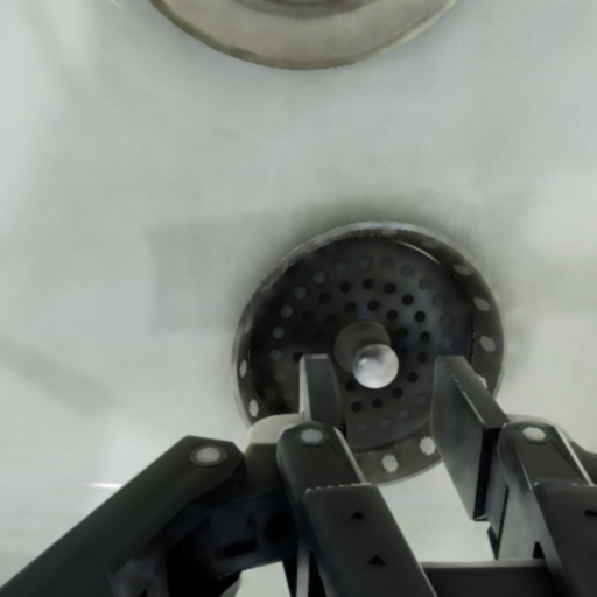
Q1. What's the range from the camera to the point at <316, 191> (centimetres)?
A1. 21.0 centimetres

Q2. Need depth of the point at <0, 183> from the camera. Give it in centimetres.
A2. 20.2 centimetres

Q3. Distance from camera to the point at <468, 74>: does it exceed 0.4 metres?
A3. No

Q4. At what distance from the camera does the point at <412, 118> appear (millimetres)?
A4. 203 millimetres

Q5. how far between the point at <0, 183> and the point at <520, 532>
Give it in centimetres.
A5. 16.8 centimetres

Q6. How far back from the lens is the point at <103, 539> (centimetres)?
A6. 9.6 centimetres

